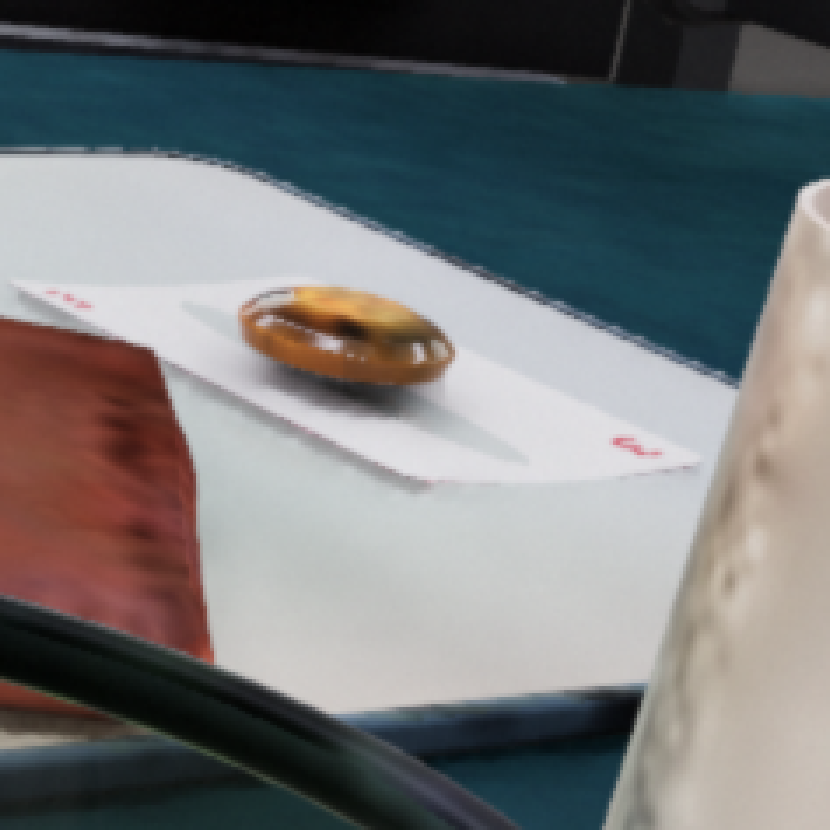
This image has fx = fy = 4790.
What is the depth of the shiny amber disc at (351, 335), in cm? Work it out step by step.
Real size ~ 3.0 cm
Opposite edges: (238, 313), (454, 356)
Size in the image = sqrt((454 - 238)**2 + (356 - 313)**2) = 220 px
Depth = focal length * real size / size in the image = 4790 * 3.0 / 220 = 65.3 cm
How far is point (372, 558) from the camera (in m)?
0.583
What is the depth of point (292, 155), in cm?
83.1
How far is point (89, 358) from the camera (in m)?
0.597
